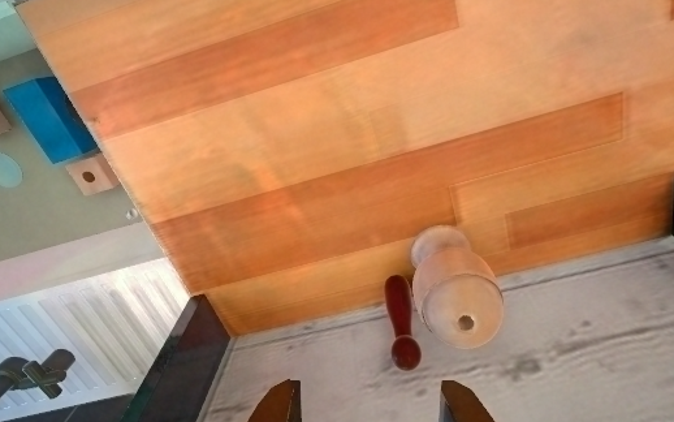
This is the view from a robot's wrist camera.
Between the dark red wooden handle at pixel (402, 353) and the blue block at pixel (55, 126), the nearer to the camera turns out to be the dark red wooden handle.
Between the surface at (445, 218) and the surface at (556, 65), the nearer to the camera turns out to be the surface at (556, 65).
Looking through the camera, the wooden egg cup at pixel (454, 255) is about 20 centimeters away.
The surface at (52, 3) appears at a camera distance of 20 centimeters.
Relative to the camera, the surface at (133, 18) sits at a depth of 20 centimeters.
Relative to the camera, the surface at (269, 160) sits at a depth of 23 centimeters.
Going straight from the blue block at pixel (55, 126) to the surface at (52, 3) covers 13 centimeters.
